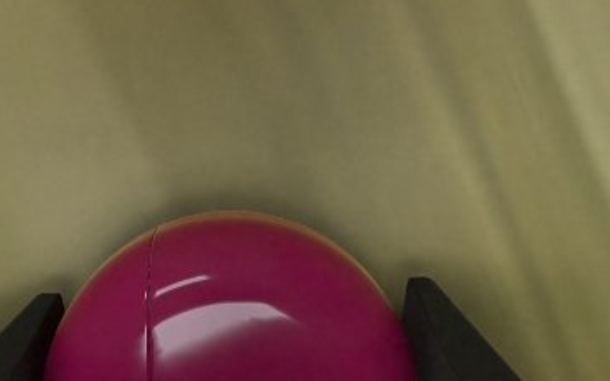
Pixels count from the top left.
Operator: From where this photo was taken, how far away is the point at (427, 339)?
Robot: 0.101 m
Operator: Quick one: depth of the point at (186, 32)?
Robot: 0.115 m
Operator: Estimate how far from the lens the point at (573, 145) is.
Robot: 0.120 m
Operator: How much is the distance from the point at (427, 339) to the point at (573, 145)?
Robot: 0.040 m
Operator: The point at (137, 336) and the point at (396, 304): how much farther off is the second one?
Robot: 0.026 m
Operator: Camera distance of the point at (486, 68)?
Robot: 0.118 m
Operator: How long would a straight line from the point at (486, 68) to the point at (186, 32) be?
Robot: 0.043 m
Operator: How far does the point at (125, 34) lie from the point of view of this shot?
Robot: 0.114 m
